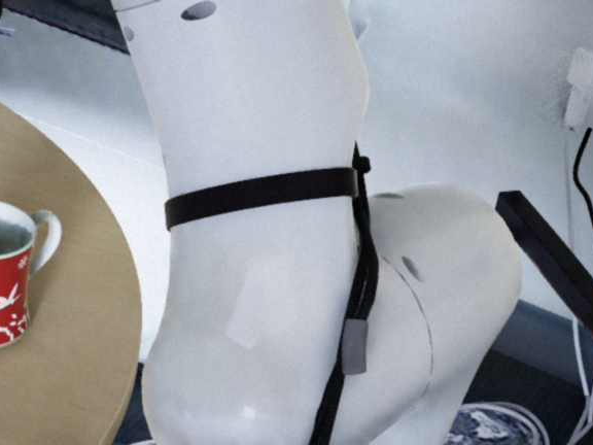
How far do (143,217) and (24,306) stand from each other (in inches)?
39.70

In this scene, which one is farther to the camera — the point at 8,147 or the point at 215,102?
the point at 8,147

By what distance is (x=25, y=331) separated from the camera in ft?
5.42

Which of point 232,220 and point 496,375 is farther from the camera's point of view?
point 496,375

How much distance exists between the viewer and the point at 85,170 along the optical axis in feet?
8.73

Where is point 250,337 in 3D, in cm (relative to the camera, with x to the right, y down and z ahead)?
(-2.1, 5.4, 91.0)

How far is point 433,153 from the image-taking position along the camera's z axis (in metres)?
2.98

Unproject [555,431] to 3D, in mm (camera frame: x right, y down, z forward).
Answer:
(387, 312, 2909)

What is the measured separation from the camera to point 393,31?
2.93m

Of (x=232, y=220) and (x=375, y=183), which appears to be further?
(x=375, y=183)

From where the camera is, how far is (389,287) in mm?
966

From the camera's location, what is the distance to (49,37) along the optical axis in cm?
259.2

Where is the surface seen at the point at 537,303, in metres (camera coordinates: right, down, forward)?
(0.372, 0.125, 2.998)

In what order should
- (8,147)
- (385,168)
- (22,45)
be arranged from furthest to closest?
(385,168) → (22,45) → (8,147)

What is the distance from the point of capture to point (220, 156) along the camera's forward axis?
3.091 feet

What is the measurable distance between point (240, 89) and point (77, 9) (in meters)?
1.66

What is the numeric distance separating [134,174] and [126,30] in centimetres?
166.0

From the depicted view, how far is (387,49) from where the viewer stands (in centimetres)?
294.8

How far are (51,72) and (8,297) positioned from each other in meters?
1.04

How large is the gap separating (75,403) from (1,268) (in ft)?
0.41

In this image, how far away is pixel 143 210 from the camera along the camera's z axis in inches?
104.08

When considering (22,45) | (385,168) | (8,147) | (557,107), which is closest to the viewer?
(8,147)

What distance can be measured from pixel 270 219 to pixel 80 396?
69.4cm
